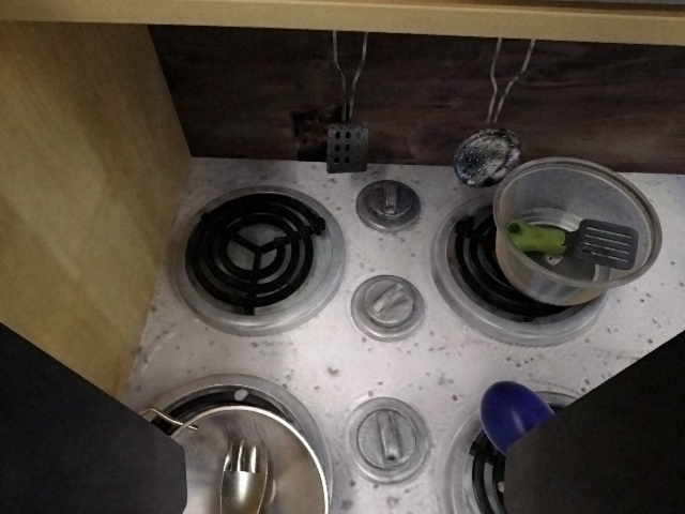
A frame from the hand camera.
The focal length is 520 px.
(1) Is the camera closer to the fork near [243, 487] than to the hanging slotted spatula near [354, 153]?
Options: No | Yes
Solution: Yes
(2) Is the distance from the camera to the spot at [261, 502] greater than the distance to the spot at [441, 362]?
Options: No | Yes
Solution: No
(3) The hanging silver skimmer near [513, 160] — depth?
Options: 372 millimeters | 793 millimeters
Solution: 372 millimeters
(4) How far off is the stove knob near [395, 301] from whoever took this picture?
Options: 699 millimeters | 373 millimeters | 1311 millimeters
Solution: 373 millimeters
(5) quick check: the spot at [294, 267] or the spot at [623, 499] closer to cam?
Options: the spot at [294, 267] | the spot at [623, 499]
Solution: the spot at [623, 499]
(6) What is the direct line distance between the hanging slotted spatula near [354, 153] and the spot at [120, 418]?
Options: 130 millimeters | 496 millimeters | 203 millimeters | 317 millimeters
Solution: 317 millimeters
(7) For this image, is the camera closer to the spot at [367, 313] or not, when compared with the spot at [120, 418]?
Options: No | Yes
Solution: No
